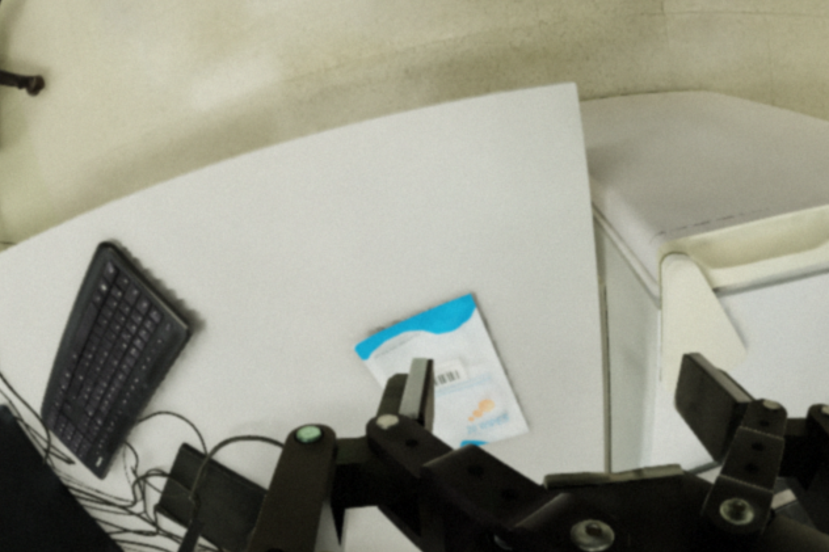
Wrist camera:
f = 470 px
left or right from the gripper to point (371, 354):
Left.
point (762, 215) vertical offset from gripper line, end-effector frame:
Up by 0.04 m.
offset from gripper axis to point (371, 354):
Left by 0.13 m; down by 0.13 m.
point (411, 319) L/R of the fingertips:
Left.
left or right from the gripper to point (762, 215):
Right.
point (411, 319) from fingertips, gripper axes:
Left by 0.09 m; down by 0.09 m; forward by 0.28 m.
